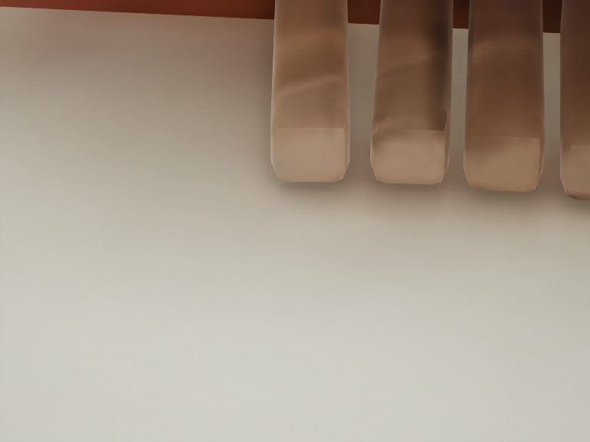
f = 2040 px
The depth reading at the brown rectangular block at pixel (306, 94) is 0.479 m.
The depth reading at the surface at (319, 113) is 0.472 m.
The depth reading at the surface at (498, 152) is 0.467 m.
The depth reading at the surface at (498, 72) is 0.486 m.
